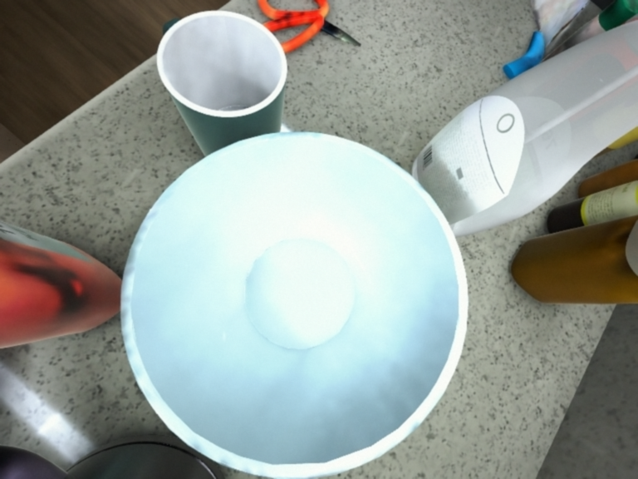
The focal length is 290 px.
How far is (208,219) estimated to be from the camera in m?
0.21

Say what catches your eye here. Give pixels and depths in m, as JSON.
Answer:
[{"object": "light blue container", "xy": [235, 294], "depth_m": 0.221}, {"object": "green mug", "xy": [216, 100], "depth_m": 0.291}, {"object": "red orange scissors", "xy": [297, 41], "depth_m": 0.335}]

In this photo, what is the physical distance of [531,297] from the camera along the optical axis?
1.072ft

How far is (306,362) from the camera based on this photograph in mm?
207

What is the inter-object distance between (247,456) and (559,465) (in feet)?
1.05

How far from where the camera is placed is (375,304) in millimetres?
220

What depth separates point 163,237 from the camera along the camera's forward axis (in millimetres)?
179

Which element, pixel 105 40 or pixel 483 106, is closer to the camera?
pixel 483 106

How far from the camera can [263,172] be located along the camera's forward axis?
0.21 m

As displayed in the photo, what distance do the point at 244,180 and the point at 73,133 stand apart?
20.5 cm

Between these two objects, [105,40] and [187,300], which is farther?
[105,40]

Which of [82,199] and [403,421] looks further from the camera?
[82,199]

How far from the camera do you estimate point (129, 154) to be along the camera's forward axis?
0.931 ft

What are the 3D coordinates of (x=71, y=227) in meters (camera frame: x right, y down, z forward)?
(-0.225, -0.011, 0.261)

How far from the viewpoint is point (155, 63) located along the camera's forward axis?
12.15 inches

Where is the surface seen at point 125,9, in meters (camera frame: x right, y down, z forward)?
(-0.852, -1.014, 1.271)

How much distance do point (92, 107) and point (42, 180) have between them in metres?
0.09

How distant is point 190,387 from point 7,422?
192mm
